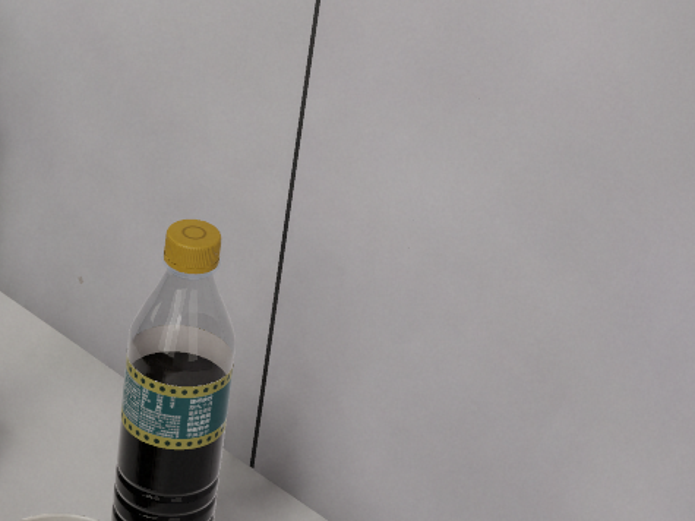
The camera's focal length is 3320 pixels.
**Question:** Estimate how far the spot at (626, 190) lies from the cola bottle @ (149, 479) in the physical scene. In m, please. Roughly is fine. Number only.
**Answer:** 0.3

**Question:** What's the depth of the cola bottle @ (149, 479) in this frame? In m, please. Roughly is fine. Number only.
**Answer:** 1.9

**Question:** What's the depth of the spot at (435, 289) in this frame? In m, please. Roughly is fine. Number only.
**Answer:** 1.9

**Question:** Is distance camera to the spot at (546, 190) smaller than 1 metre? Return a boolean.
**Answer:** False

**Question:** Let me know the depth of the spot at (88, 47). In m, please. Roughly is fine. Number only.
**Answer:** 2.0

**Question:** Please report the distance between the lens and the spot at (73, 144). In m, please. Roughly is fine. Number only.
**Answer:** 2.1

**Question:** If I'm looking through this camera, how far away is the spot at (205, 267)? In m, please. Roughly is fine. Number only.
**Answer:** 1.8

